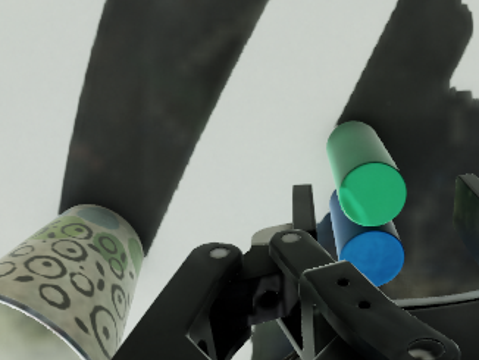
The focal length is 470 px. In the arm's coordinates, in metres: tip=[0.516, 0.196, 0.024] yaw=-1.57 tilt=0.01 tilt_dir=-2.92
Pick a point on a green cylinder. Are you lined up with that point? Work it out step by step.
Green cylinder: pixel (353, 144)
Where the gripper would land: (374, 183)
Gap right in the picture ≈ -0.006 m
Gap up in the picture ≈ 0.010 m
Picture right, in the arm's axes = (cos(yaw), sin(yaw)) = (cos(-1.57), sin(-1.57)) = (0.001, -1.000)
Picture up, in the arm's axes = (-sin(yaw), cos(yaw)) = (1.000, 0.001)
Move = gap right × picture right + gap up × picture up = -0.006 × (0.001, -1.000) + 0.010 × (1.000, 0.001) = (0.010, 0.006) m
Target = tip + move = (0.516, 0.196) + (0.010, 0.006) = (0.526, 0.202) m
Distance to move = √(0.010² + 0.006²) = 0.012 m
Lined up (within 0.02 m)? 0.012 < 0.02, so yes
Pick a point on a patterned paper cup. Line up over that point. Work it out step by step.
Patterned paper cup: pixel (43, 337)
Where the gripper would land: (374, 183)
Gap right in the picture ≈ -0.177 m
Gap up in the picture ≈ -0.085 m
Picture right, in the arm's axes = (cos(yaw), sin(yaw)) = (cos(-1.57), sin(-1.57)) = (0.001, -1.000)
Picture up, in the arm's axes = (-sin(yaw), cos(yaw)) = (1.000, 0.001)
Move = gap right × picture right + gap up × picture up = -0.177 × (0.001, -1.000) + (-0.085) × (1.000, 0.001) = (-0.085, 0.177) m
Target = tip + move = (0.516, 0.196) + (-0.085, 0.177) = (0.431, 0.373) m
Distance to move = √((-0.085)² + 0.177²) = 0.196 m
Lined up before the move (within 0.02 m)? 0.196 ≥ 0.02, so no
